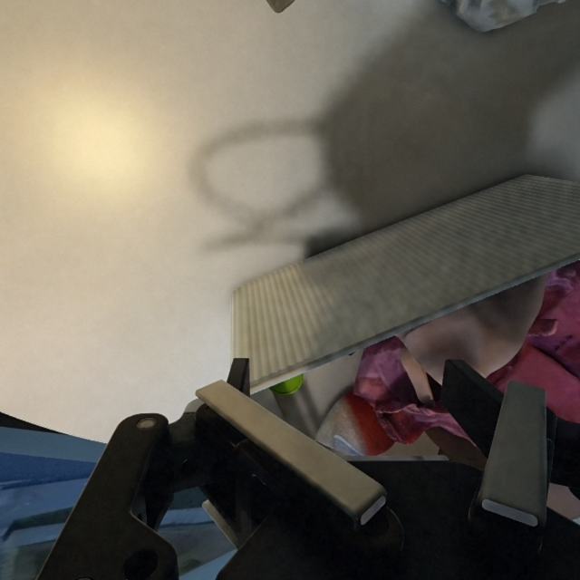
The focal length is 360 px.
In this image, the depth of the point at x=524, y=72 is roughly 343mm.
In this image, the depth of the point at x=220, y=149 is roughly 323mm.
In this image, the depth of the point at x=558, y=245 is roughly 253mm.
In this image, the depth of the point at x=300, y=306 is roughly 298mm.
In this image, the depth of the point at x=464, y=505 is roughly 78mm.
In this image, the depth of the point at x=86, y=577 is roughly 60mm.
